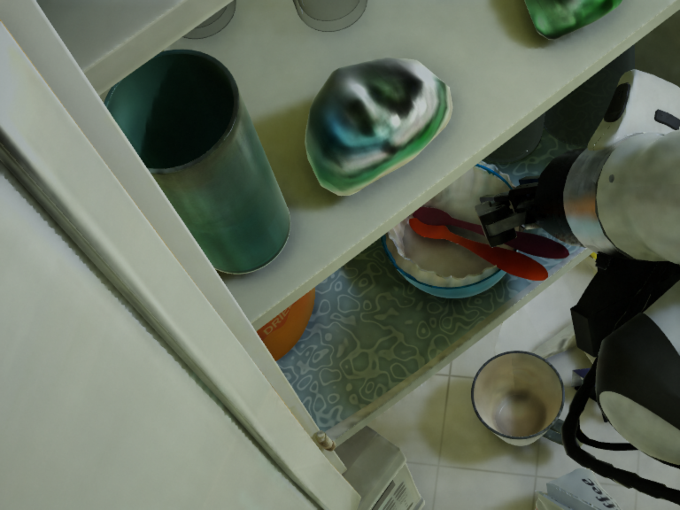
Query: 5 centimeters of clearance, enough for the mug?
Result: no
